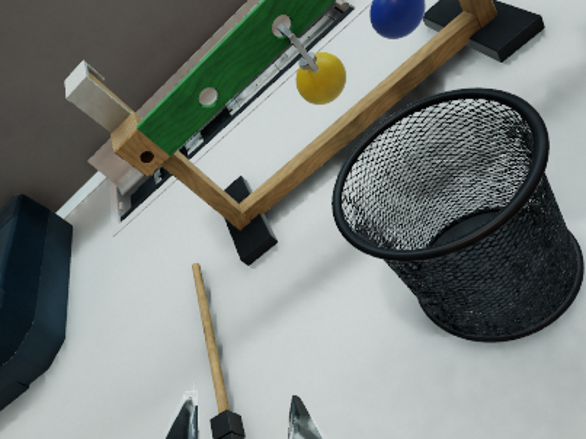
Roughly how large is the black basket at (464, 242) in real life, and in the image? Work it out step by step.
True size: about 13.0 cm
Edge pixels: (419, 100), (488, 342)
Size in the image = sqrt((488 - 419)^2 + (342 - 100)^2) = 252 px
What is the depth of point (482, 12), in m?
0.341
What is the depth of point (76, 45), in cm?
58.4
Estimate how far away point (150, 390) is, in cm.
40.7
